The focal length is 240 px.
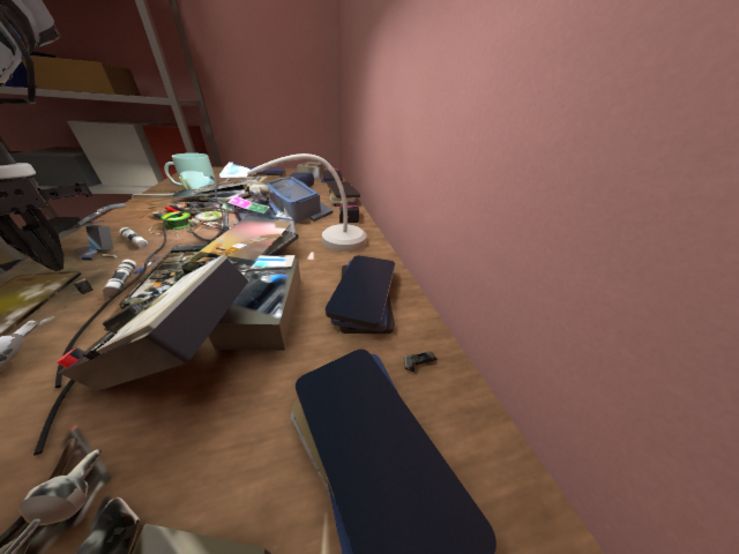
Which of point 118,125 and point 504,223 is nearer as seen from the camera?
point 504,223

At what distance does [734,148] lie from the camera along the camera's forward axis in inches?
3.78

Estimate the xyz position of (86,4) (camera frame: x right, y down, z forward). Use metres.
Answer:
(-1.365, -1.315, 1.134)

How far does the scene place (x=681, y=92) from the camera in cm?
10.9

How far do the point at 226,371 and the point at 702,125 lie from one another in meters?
0.358

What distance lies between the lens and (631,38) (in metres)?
0.125

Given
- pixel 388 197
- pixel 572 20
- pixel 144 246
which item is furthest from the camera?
pixel 388 197

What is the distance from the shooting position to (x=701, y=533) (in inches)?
4.38

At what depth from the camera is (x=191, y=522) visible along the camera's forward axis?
151 millimetres

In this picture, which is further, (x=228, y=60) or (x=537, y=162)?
(x=228, y=60)

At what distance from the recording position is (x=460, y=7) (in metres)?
0.262

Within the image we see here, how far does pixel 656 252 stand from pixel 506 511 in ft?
0.622

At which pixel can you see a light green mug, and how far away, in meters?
[192, 166], 0.638 meters

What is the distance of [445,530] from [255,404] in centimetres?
16.8

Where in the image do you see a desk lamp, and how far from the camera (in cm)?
[344, 239], 44.7 cm

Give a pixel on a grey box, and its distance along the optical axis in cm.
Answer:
(148, 335), 15.1 cm

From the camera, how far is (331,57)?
140.9 cm

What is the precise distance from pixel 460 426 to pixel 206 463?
0.673 ft

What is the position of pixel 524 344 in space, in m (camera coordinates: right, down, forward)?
(0.135, 0.059, 0.204)

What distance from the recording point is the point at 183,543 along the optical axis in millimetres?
128
